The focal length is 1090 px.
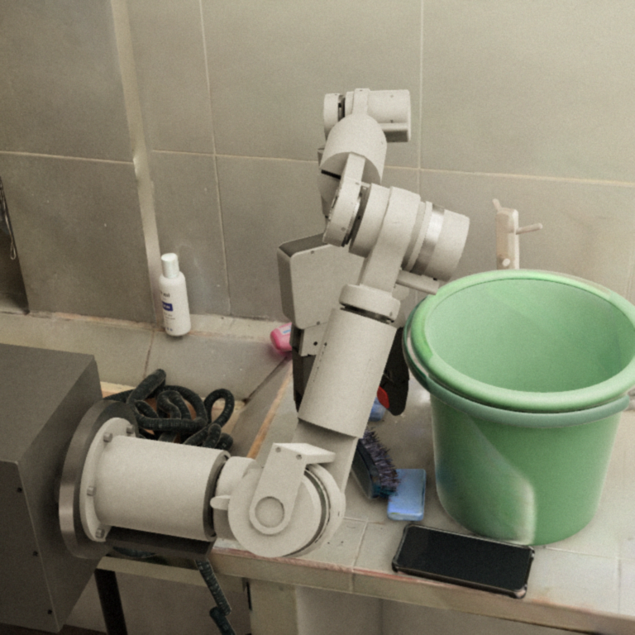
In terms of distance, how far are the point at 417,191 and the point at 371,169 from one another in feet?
1.824

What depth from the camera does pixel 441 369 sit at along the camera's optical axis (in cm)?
135.9

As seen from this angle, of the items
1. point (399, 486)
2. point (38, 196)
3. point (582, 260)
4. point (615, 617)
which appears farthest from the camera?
point (38, 196)

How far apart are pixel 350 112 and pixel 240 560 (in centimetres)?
62.8

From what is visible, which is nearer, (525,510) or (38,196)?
(525,510)

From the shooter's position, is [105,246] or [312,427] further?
[105,246]

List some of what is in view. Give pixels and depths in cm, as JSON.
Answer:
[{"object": "green bucket", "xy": [532, 403], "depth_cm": 130.2}, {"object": "wooden peg stand", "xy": [503, 243], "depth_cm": 164.6}, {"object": "black phone", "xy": [471, 572], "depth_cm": 144.1}, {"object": "white bottle", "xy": [180, 304], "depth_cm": 191.8}, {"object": "dark corrugated hose", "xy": [193, 427], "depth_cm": 176.8}, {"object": "dark grey scrub brush", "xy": [374, 462], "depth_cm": 157.2}]

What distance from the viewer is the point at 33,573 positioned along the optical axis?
3.679 ft

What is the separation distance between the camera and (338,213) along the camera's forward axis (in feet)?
3.704

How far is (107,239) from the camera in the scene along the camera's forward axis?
1.907 meters

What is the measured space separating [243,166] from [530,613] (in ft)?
2.793

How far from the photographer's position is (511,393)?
131.2cm

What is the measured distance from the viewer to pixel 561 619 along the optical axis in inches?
55.70

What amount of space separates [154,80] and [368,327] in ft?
2.694

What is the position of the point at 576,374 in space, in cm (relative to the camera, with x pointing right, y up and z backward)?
(37.5, -8.3, -157.7)

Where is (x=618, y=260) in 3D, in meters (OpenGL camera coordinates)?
(0.480, 0.092, -1.740)

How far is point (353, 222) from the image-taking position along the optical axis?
113.2 centimetres

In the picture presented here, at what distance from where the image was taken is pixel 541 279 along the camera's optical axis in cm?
154.0
